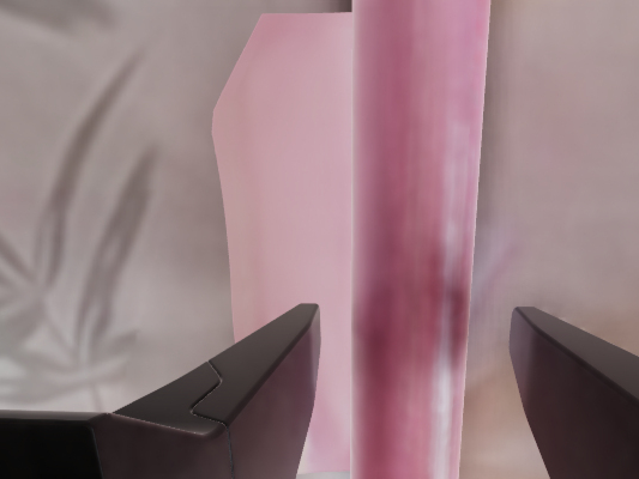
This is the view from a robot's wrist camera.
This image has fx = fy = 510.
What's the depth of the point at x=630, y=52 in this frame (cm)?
10.1
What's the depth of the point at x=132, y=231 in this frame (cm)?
12.3
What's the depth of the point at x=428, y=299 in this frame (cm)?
9.4
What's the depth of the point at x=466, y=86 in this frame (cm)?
8.6
